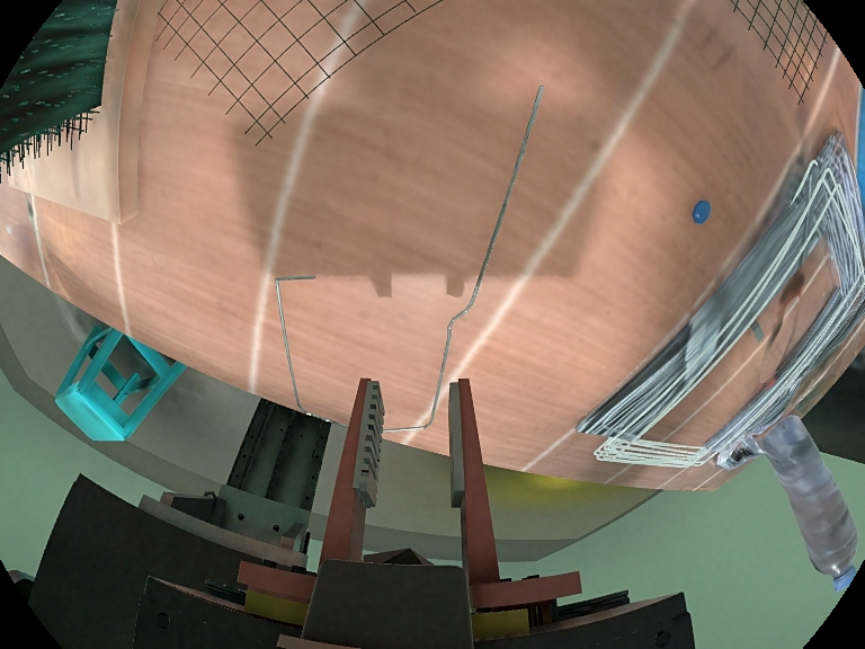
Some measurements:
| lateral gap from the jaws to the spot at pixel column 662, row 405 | right by 17.8 centimeters |
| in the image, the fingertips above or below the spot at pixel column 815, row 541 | above |
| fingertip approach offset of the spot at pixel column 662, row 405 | 3.9 centimeters |
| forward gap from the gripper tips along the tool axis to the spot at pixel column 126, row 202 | 5.2 centimeters |
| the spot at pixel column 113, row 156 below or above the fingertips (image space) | above |
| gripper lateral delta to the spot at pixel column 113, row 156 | left by 14.4 centimeters |
